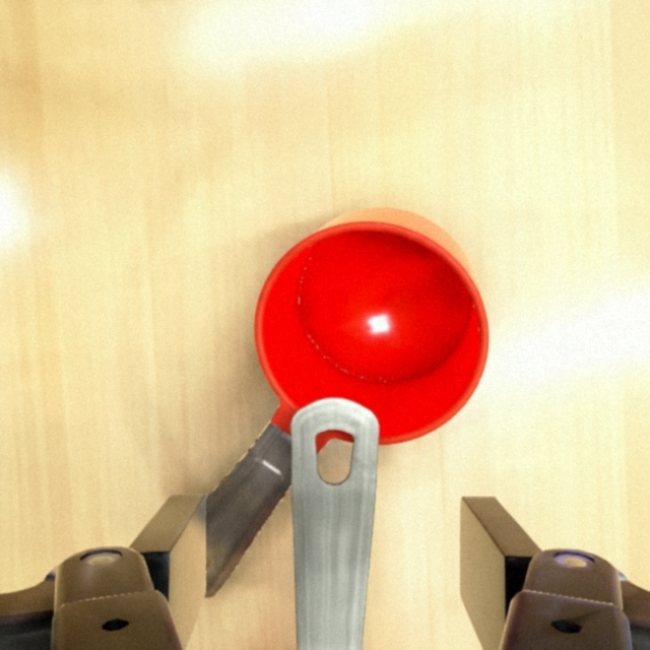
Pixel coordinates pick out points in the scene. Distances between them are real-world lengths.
Between the spot at <567, 632> and the spot at <116, 580>, the distance is 5.5 cm.
The estimated distance from the spot at <404, 481> to the small red measuring cup @ <341, 334> is 4.6 cm.
Looking through the camera, the spot at <343, 579> is about 15.2 cm away.
Seen from the camera, the small red measuring cup @ <341, 334> lies at a depth of 18.7 cm.
The camera sees the spot at <404, 481> at a depth of 19.4 cm.
